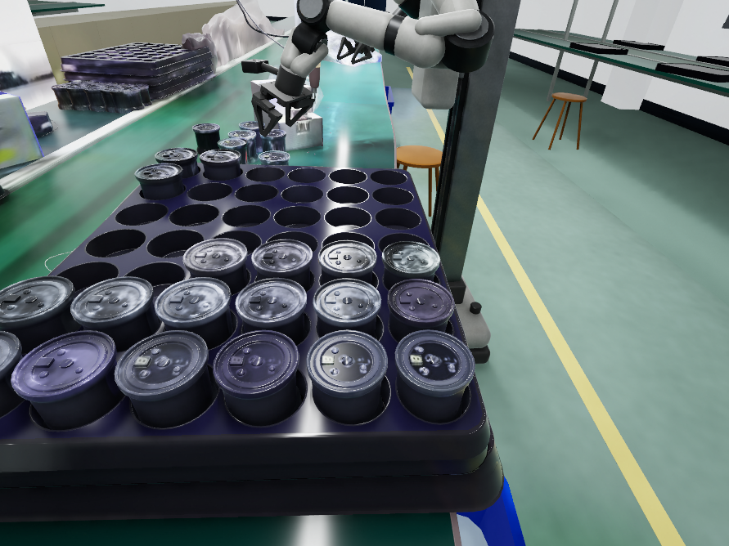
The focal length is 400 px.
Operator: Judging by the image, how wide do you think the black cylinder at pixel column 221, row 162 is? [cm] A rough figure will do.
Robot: ~6 centimeters
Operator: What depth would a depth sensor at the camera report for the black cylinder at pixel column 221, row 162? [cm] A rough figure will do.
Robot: ~72 centimeters
